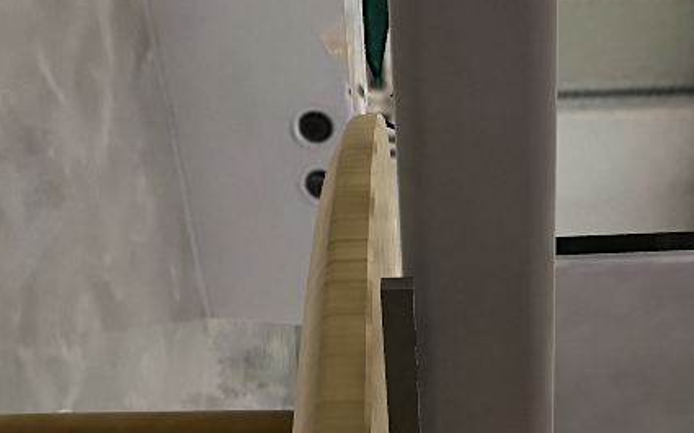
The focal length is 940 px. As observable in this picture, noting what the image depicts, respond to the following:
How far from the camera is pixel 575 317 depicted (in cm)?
46.4

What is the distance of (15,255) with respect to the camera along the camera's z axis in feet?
5.591

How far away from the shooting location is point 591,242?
47.1 cm

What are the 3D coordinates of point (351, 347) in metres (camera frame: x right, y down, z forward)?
(0.001, 0.027, 0.195)

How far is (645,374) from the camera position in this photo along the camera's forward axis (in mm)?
478

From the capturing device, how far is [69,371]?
194.5cm

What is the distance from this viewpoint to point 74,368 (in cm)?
197.3

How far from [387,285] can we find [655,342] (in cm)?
45.3

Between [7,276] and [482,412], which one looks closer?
[482,412]

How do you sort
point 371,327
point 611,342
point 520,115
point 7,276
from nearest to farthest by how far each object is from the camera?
1. point 520,115
2. point 371,327
3. point 611,342
4. point 7,276

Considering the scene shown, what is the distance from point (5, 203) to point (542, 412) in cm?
173.4

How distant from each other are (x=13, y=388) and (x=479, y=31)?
5.806ft

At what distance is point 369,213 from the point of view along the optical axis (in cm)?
23.4

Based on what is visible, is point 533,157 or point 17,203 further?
point 17,203

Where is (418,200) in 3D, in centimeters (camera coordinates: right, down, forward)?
(0.4, -0.1, 4.6)

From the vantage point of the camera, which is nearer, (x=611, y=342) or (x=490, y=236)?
(x=490, y=236)

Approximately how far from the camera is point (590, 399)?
0.487 m

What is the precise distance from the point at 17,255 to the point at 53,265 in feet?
0.556

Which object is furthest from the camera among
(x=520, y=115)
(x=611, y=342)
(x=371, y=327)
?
(x=611, y=342)

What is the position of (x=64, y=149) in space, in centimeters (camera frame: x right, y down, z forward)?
(-59.0, -14.0, 196.1)

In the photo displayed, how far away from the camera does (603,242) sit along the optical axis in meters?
0.471

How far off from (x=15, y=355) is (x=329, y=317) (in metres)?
1.616
